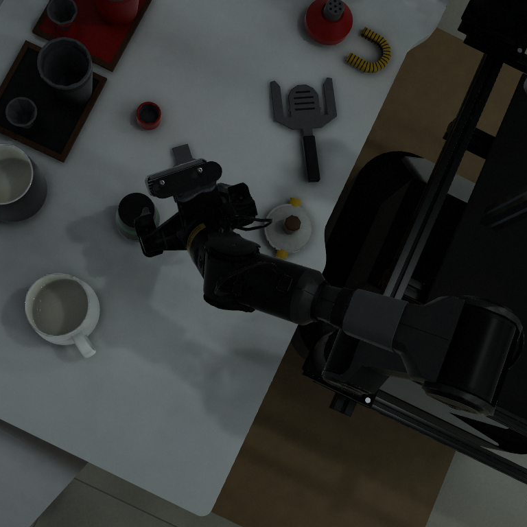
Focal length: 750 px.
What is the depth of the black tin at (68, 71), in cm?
108.3
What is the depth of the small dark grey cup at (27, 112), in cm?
101.8
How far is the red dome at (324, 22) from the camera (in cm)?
110.9
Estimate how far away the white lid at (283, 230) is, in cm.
108.7
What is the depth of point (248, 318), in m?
1.060
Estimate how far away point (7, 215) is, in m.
1.011
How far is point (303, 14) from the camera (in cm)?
114.0
